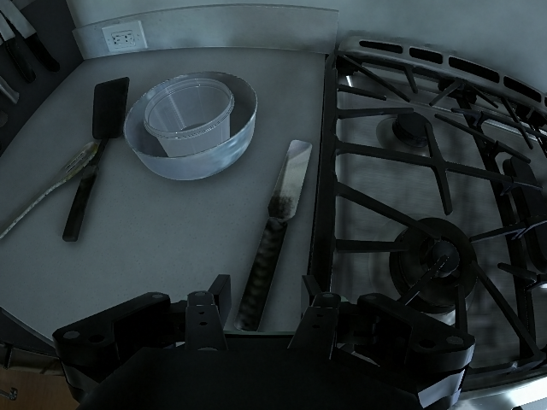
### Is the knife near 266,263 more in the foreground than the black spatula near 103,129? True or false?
True

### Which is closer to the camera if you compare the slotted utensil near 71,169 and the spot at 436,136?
The slotted utensil near 71,169

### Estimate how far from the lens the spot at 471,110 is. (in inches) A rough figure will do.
15 inches

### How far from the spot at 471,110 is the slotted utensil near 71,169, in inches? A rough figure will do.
26 inches

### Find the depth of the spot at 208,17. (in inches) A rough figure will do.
19 inches

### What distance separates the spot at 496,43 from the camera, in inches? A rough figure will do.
16 inches

